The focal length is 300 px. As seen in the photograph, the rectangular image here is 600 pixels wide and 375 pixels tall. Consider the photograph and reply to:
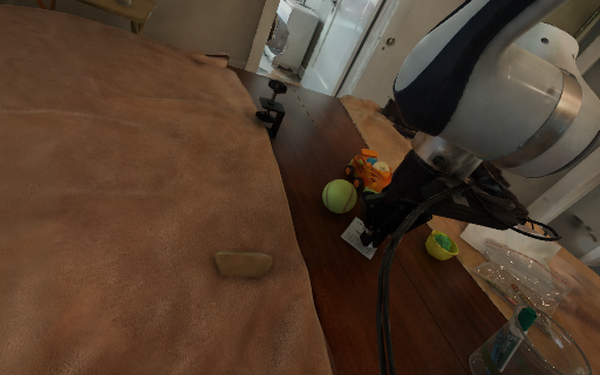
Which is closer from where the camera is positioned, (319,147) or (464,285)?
(464,285)

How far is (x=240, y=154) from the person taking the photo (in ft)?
1.896

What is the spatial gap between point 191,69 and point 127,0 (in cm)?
62.4

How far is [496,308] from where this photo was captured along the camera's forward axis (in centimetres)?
54.6

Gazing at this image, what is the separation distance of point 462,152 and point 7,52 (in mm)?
763

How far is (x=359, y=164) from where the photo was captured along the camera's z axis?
68.5 centimetres

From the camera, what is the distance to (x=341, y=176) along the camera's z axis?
0.687m

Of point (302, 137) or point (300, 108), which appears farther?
point (300, 108)

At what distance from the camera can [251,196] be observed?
499 mm

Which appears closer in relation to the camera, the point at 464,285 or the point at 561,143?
the point at 561,143

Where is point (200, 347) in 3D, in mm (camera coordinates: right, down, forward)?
(-97, 157, 292)

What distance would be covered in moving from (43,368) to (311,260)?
1.016 feet

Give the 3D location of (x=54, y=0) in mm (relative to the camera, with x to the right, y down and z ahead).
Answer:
(-961, -732, 1166)

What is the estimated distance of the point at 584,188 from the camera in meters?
1.743

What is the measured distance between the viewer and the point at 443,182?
342mm

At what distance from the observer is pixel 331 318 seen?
390 mm

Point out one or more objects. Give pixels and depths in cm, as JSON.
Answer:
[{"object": "black clamp", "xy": [270, 107], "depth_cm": 64.1}, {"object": "small yellow bowl", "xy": [431, 241], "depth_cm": 57.8}, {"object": "tennis ball", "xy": [340, 200], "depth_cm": 52.8}, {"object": "clear plastic bag", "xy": [500, 265], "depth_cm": 60.7}]

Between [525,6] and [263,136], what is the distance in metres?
0.511
